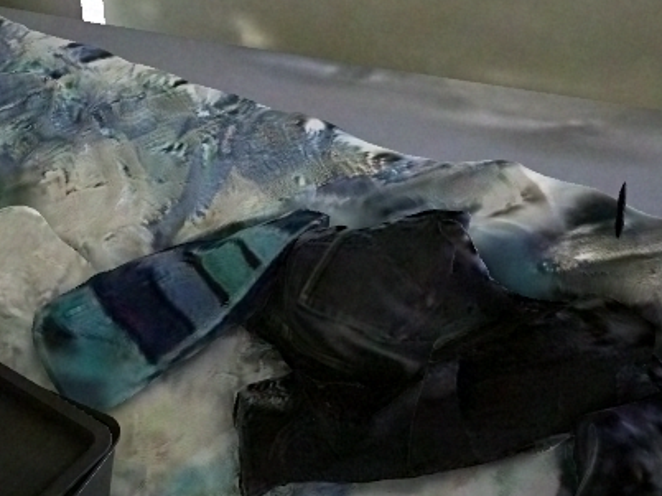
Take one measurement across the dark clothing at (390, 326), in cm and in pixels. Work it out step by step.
Actual size ≈ 29.1 cm
Edges: (376, 225), (412, 477)
Size in the image = √((412 − 376)² + (477 − 225)²) = 255 px
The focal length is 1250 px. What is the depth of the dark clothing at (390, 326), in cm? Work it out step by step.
Depth = focal length × actual size ÷ size in the image = 1250 × 29.1 ÷ 255 = 142.6 cm
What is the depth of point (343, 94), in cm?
197.2
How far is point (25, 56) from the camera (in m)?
1.885
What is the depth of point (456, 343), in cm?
140.5
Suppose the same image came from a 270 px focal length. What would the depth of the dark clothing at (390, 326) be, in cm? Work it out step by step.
Depth = focal length × actual size ÷ size in the image = 270 × 29.1 ÷ 255 = 30.8 cm
